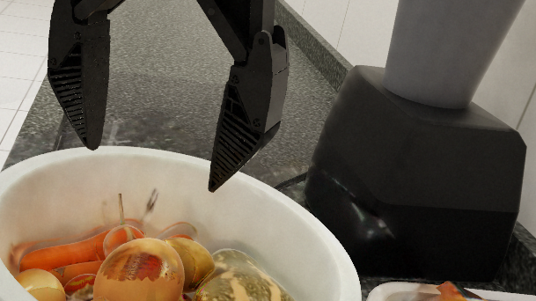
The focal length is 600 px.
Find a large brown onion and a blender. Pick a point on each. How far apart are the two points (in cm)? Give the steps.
Large brown onion: pixel (136, 295), depth ≈ 37.7 cm
Blender: pixel (406, 208), depth ≈ 53.5 cm
Gap across the image ≈ 23.1 cm
Depth gap = 53.5 - 37.7 = 15.8 cm
Total distance = √(gap across the image² + depth gap²) = √(23.1² + 15.8²) = 28.0 cm
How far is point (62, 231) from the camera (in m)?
0.475
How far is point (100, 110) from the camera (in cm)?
36.9
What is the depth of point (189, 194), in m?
0.505
